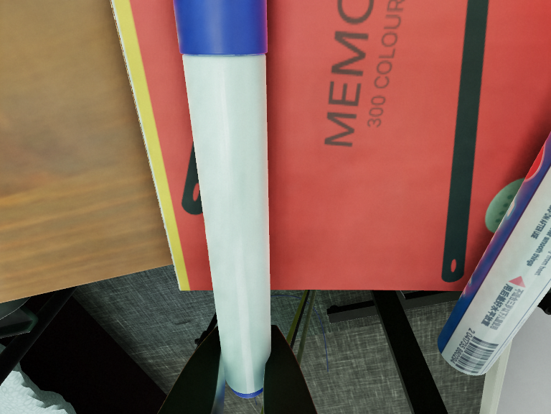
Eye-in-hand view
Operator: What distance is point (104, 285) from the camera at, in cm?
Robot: 118 cm.
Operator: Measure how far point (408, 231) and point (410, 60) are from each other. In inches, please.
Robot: 2 in.
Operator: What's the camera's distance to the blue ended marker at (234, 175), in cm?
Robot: 6 cm.
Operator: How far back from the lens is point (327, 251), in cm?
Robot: 9 cm.
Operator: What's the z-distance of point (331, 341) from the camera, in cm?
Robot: 138 cm.
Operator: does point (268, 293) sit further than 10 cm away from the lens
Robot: No.
